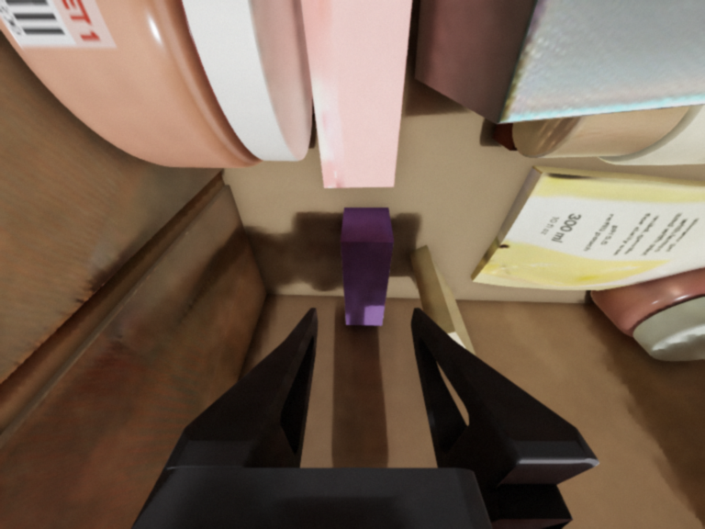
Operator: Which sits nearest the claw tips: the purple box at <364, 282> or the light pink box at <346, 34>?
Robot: The purple box.
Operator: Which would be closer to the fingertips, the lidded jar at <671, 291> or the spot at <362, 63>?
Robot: The spot at <362, 63>.
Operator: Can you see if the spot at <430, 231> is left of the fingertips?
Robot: Nope.
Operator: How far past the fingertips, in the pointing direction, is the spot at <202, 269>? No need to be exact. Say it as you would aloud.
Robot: Three centimetres.
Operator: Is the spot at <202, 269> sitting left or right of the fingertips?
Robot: Left.
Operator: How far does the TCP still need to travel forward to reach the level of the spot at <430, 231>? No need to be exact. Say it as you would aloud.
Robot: Ten centimetres.
